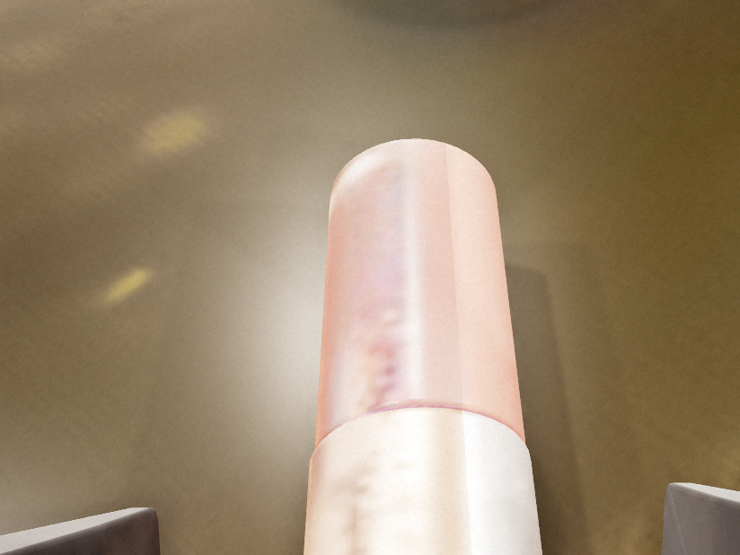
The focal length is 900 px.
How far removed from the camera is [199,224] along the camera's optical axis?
0.502 ft

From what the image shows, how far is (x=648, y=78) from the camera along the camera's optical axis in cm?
17.2

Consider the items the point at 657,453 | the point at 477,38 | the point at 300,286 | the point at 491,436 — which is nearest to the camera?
the point at 491,436

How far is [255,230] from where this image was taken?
0.497ft

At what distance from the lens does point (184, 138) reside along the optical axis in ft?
0.548

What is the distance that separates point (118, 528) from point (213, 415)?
0.042 m

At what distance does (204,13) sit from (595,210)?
9.6 centimetres

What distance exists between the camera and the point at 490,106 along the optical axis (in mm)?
169

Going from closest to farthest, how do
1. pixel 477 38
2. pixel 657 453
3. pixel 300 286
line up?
pixel 657 453, pixel 300 286, pixel 477 38

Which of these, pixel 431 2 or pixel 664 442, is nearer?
pixel 664 442

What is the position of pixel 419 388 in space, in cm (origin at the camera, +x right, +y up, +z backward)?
(0.6, -1.2, -9.9)

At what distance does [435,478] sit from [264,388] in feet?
0.149

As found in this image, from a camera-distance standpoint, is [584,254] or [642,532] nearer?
[642,532]

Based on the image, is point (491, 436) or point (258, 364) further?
point (258, 364)

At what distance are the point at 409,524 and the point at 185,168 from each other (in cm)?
9.3

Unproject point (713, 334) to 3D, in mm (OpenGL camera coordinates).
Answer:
(52, -9, -133)

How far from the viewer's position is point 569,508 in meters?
0.117

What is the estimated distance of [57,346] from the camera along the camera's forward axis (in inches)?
5.45

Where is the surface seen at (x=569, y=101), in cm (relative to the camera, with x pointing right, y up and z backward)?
(3.8, 3.4, -16.9)

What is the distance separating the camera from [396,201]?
11.8 cm

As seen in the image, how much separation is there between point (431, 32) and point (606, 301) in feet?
0.250

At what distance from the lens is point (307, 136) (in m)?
0.166

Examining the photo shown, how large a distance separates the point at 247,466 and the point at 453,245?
4.1 centimetres
